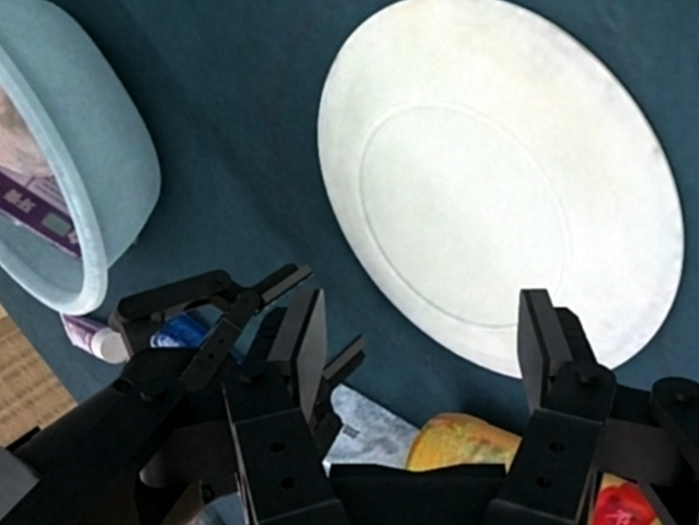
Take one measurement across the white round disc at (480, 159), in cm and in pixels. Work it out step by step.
True span ≈ 19.9 cm
Edges: (372, 15), (629, 358)
Span in pixels = sqrt((629 - 372)^2 + (358 - 15)^2) = 429 px
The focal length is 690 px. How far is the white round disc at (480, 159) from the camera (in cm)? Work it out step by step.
Depth = focal length * true span / span in pixels = 690 * 19.9 / 429 = 32.0 cm
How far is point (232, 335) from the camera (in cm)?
35.4
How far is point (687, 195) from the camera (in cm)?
27.4
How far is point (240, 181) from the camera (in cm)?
46.4
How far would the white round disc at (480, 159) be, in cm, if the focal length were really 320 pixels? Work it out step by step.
Depth = focal length * true span / span in pixels = 320 * 19.9 / 429 = 14.8 cm
